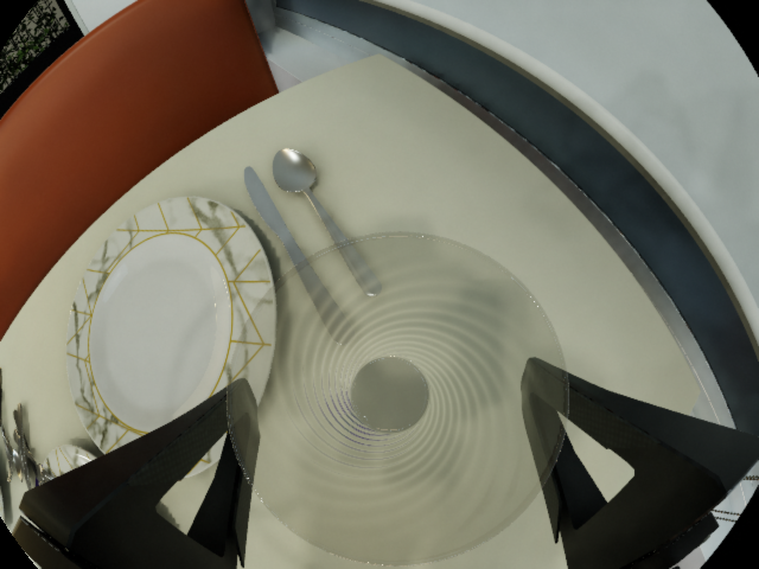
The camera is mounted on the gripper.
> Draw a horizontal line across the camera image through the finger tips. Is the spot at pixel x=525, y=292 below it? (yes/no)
No
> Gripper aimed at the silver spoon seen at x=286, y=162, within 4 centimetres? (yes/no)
No
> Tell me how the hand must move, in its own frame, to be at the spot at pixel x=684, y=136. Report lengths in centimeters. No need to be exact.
19 to the right, then 11 up, then 6 forward
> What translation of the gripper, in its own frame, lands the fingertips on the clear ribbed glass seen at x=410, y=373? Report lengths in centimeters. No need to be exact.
2 to the right, then 7 down, then 9 forward
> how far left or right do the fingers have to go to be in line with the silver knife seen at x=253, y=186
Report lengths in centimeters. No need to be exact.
11 to the left
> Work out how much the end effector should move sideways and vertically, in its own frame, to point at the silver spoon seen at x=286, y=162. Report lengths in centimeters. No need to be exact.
8 to the left, then 6 up
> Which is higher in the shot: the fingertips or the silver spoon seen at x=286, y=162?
The silver spoon seen at x=286, y=162
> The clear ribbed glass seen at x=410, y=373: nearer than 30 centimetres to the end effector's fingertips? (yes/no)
Yes
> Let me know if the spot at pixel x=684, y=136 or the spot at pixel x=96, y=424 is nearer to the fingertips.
spot at pixel x=684, y=136
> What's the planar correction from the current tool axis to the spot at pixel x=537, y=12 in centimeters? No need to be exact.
12 to the right, then 19 up
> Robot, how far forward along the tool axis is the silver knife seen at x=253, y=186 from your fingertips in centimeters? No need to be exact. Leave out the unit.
21
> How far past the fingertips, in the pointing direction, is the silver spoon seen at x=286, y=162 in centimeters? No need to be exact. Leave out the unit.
22
